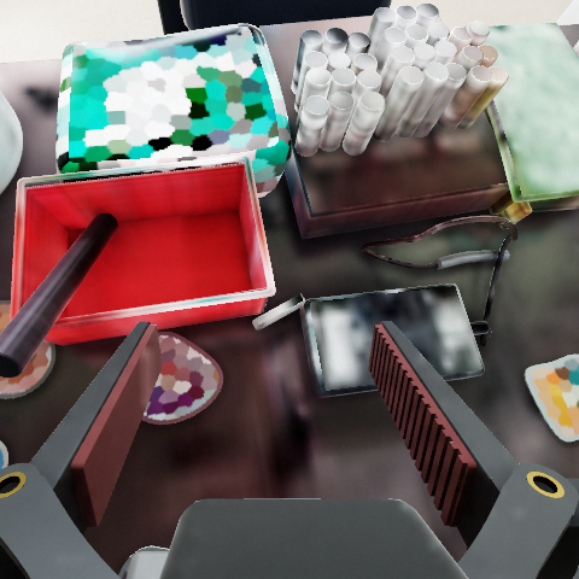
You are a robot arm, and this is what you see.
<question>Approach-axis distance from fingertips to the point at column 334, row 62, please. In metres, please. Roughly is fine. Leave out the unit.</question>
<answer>0.13</answer>
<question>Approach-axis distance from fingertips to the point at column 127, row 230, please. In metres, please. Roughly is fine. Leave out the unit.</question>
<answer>0.12</answer>
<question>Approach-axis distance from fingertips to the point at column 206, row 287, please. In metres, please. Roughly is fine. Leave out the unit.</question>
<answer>0.09</answer>
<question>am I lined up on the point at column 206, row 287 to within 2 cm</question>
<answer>Nope</answer>
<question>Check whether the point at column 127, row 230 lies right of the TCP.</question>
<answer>Nope</answer>
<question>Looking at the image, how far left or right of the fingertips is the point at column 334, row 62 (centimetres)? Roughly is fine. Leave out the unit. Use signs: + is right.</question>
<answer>5</answer>
